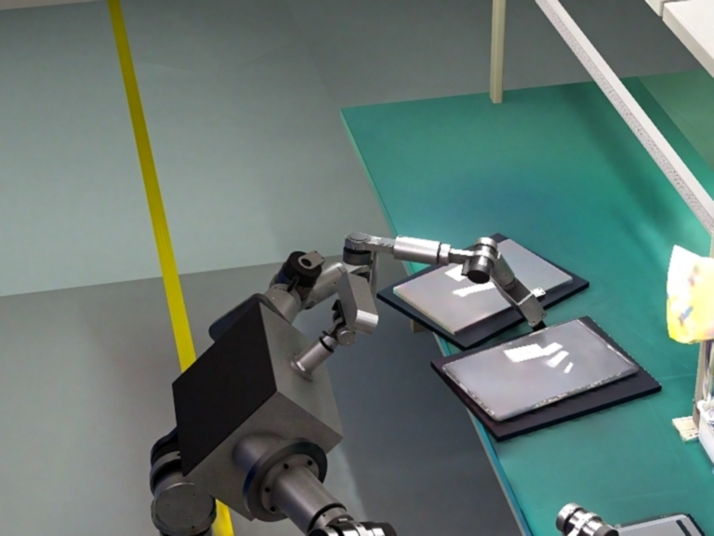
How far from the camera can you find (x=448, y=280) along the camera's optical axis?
13.566 ft

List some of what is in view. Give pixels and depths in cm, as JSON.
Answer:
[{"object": "grey panel", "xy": [496, 391], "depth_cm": 374.2}]

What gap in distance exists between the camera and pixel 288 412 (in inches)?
119.60

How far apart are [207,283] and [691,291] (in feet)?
7.903

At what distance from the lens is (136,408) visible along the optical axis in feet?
16.458

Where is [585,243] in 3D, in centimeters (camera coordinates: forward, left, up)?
(432.5, -57.2, 6.2)

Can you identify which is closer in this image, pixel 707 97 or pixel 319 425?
pixel 319 425

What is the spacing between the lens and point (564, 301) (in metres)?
4.101

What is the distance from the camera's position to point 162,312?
5440mm

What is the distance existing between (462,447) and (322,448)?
1.796 meters

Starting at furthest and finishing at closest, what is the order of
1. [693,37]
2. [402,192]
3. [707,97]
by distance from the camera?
1. [707,97]
2. [402,192]
3. [693,37]

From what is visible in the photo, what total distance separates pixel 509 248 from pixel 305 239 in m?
1.644

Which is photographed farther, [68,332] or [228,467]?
[68,332]

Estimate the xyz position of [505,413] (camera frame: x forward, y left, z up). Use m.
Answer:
(3.674, -0.316, -0.310)

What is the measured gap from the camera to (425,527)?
179.40 inches

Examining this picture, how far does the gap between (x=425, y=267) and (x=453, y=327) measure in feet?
1.012

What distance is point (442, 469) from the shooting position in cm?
476.0

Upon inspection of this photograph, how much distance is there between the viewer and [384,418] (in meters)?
4.960
